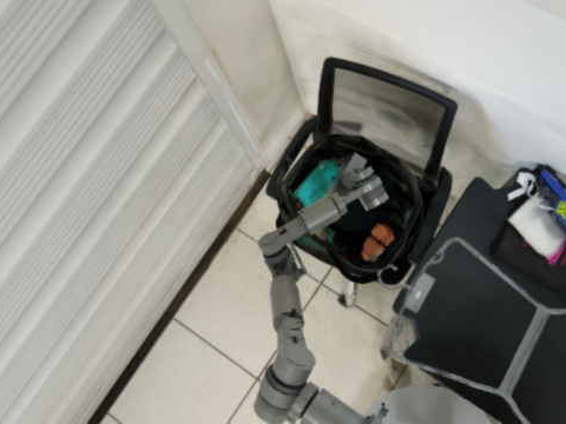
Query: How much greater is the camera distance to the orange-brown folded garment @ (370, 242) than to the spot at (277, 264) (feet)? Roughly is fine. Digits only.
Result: 1
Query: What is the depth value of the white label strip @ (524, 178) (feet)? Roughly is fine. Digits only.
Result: 6
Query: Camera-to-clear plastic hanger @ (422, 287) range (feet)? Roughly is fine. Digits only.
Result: 6
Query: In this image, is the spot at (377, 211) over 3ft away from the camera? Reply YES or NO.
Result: YES
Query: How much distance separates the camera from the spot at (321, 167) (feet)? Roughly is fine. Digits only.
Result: 7
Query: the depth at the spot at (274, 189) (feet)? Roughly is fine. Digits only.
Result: 7
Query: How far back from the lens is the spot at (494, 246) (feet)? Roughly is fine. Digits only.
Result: 6
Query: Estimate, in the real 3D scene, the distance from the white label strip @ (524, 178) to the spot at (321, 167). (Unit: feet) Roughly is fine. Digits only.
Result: 2
